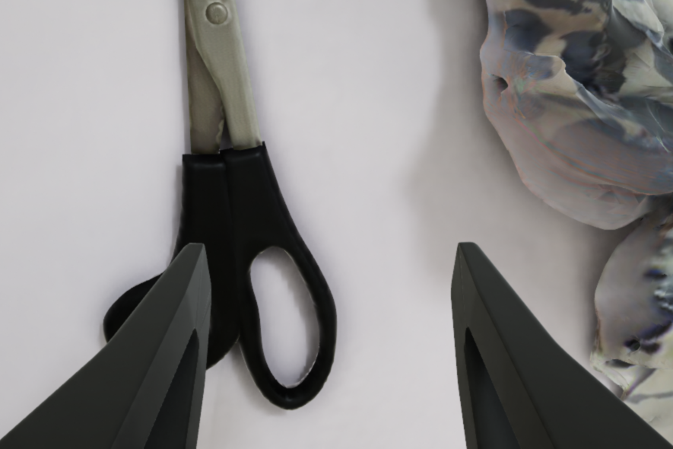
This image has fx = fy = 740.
the black handled scissors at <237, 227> separation from fingertips: 0.084 metres
fingertip-to-point <668, 269> distance: 0.114 metres
end effector to point <598, 335> axial: 0.064 metres
L/R of point <598, 335> w.r.t. gripper: Right
